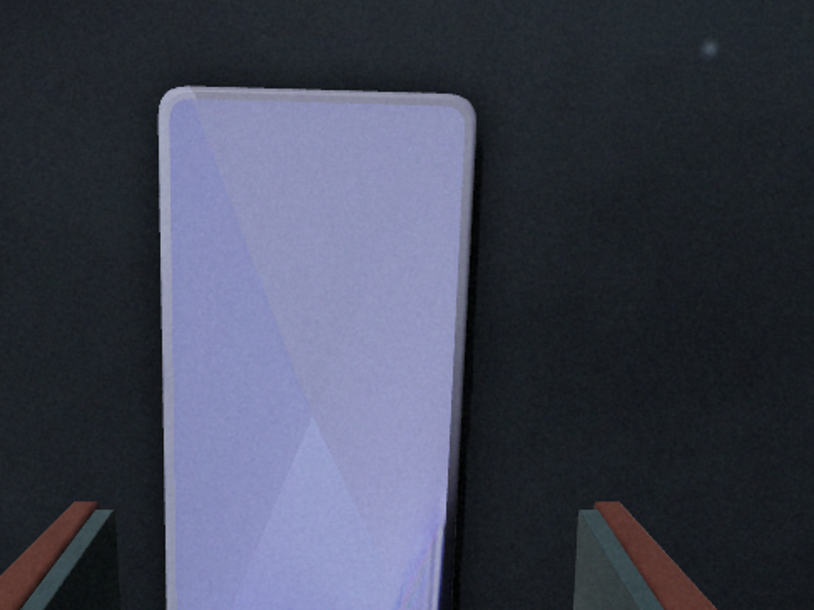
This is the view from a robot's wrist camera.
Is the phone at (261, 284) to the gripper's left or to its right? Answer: left
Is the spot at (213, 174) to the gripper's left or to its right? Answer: left
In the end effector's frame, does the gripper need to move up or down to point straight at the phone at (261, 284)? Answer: up
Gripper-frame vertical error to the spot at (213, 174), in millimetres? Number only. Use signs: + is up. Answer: 63
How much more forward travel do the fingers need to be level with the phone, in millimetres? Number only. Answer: 45
